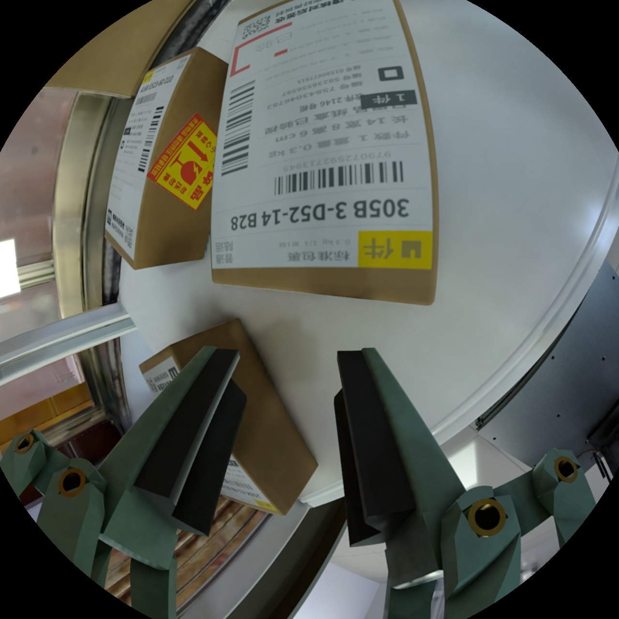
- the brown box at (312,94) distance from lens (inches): 2
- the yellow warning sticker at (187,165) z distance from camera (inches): 5
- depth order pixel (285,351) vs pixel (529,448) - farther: pixel (529,448)
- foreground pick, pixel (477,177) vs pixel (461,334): pixel (477,177)
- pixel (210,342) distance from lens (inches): 6
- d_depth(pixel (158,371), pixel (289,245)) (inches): 3
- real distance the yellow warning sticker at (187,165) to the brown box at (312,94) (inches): 4
